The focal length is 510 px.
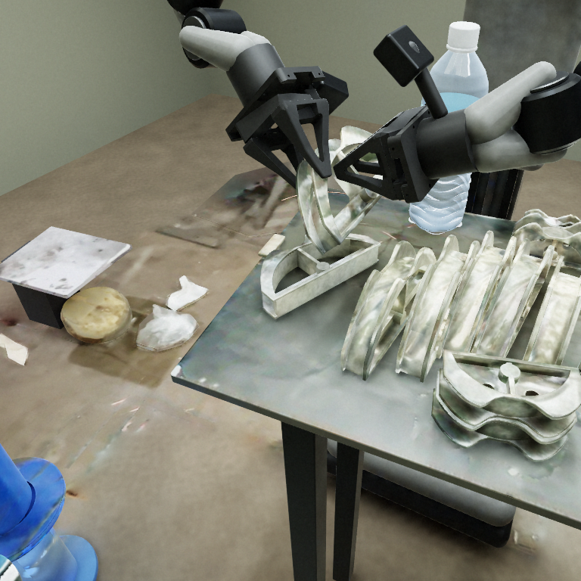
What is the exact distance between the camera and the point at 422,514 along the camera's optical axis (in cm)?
128.0

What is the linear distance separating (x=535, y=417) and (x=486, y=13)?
597 mm

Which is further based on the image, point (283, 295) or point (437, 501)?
point (437, 501)

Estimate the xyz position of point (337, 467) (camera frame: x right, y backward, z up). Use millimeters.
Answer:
(84, -921, -319)

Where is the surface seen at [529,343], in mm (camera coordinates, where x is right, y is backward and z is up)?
(234, -499, -52)

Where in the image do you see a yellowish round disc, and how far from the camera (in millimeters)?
[97, 308], 1894 millimeters

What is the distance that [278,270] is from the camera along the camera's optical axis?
2.099 ft

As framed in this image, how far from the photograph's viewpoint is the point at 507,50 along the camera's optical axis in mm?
757

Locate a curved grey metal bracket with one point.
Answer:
(379, 327)

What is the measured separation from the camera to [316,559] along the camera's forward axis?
0.73m

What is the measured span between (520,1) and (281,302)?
549mm

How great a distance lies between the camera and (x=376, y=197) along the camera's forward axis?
55.2cm

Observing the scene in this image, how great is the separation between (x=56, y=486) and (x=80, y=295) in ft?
3.31

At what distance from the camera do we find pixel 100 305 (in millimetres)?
1907

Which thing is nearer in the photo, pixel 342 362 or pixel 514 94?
pixel 514 94

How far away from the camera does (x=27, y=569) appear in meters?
1.09

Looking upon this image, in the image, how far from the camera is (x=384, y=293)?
0.52 m

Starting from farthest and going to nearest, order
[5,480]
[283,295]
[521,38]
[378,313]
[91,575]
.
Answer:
[91,575] → [5,480] → [521,38] → [283,295] → [378,313]

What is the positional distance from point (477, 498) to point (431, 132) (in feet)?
3.27
